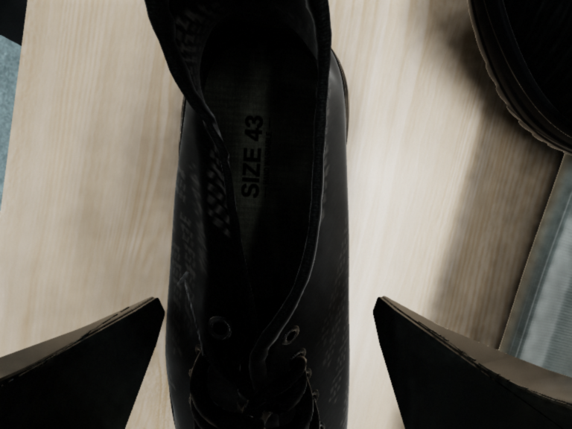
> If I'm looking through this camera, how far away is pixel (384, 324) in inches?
4.6 inches
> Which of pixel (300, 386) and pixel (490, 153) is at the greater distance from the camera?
Pixel (490, 153)
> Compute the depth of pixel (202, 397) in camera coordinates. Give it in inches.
3.7 inches
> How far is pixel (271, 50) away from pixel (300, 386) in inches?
5.7 inches
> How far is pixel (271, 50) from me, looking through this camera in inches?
6.0 inches
